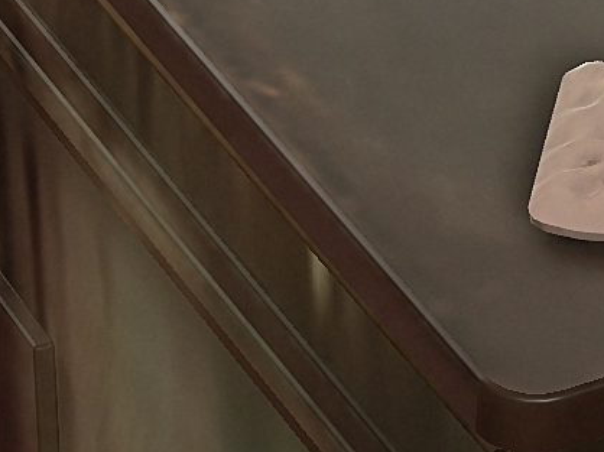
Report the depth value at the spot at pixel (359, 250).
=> About 60.2 cm
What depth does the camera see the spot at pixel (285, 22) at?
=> About 65.4 cm
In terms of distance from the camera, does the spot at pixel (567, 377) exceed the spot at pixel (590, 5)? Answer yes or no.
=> No
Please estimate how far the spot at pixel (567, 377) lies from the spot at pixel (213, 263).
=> About 10.6 cm
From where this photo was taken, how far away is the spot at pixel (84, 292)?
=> About 73.5 cm
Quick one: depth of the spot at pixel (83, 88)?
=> About 69.8 cm
